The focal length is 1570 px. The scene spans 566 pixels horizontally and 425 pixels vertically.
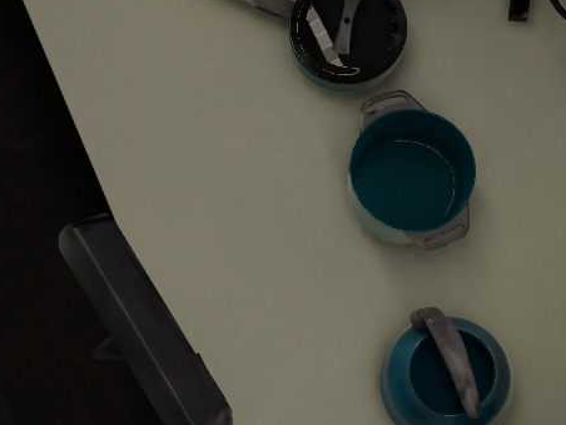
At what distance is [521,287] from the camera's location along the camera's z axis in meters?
1.46

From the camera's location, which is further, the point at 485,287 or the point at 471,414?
the point at 485,287

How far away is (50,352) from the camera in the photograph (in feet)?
7.29

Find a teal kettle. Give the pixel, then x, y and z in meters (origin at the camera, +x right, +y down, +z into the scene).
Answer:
[442, 364], at (0.147, 0.140, 1.441)

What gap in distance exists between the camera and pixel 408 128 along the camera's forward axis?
146.6 cm

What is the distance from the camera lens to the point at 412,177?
1.48m

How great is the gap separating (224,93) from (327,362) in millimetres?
277

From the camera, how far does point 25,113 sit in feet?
7.55

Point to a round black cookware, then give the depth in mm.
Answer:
(356, 34), 1471 mm

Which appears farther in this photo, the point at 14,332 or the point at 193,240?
the point at 14,332

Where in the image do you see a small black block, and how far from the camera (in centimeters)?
[517, 13], 150.2 centimeters

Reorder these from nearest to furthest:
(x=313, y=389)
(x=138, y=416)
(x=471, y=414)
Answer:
(x=471, y=414) → (x=313, y=389) → (x=138, y=416)

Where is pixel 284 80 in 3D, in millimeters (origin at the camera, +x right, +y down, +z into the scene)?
(2, -126, 1506)

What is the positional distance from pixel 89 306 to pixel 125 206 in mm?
781

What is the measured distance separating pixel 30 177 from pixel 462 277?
0.98m

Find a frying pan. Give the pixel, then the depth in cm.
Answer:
[281,5], 150.0 cm

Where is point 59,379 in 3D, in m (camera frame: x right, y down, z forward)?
(-0.314, 0.234, 2.213)

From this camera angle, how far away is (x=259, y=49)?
1.51 m

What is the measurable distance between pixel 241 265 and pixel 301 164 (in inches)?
4.41

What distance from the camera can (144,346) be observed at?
103.1 centimetres

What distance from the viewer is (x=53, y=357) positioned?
7.282 ft

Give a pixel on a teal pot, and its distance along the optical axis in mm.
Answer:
[402, 167], 1484 mm
